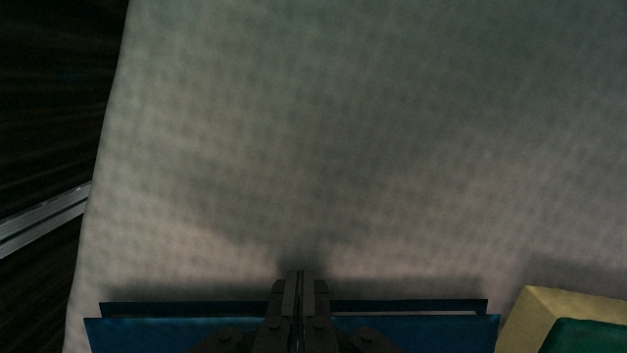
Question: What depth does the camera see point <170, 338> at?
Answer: 0.167 m.

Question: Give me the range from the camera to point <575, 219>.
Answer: 0.168 m.

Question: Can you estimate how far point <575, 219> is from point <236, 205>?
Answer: 0.176 m.

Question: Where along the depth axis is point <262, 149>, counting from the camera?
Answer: 0.158 m.

